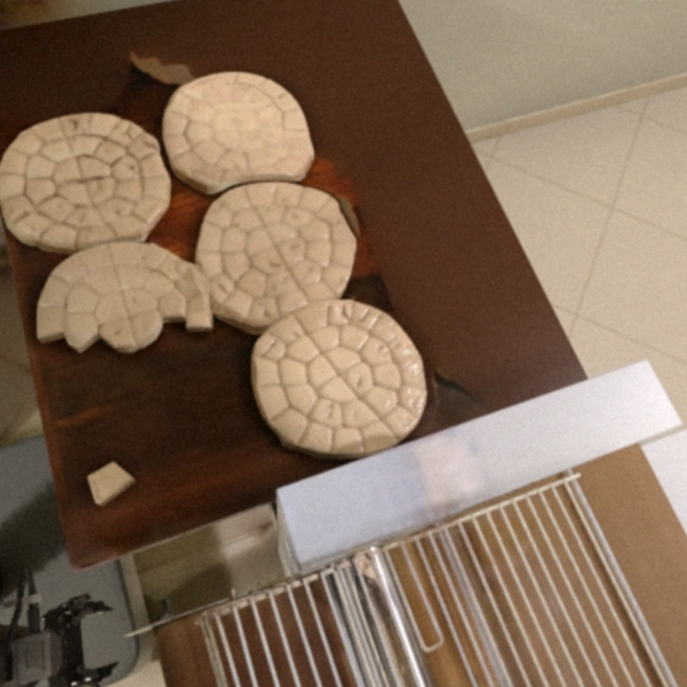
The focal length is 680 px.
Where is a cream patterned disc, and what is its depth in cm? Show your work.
Position in the image: (243, 257)
Edge pixels: (208, 279), (343, 217)
Size in pixels = sqrt((343 - 208)^2 + (279 - 217)^2) = 149 px
Actual size: about 25.4 cm
Depth = focal length * actual size / size in pixels = 680 * 25.4 / 149 = 115.9 cm
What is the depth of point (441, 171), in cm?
126.0
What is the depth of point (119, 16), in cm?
133.9
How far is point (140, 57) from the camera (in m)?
1.303
